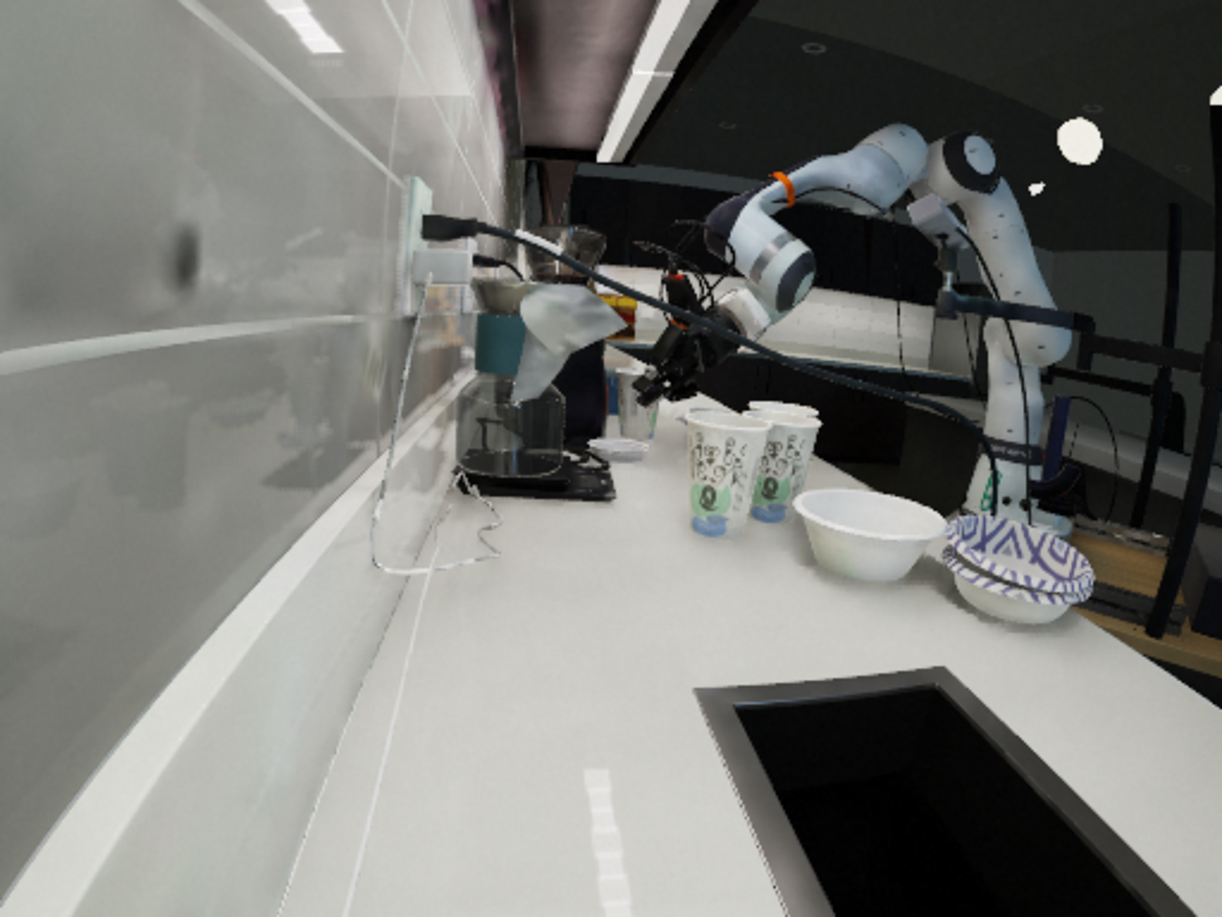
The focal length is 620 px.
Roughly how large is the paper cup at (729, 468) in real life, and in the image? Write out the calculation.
Real span ~ 13.6 cm
Edges: (729, 413), (729, 539)
Apparent span = 539 - 413 = 126 px
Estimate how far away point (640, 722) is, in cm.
32.0
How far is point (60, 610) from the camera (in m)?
0.102
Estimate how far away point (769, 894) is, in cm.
20.3
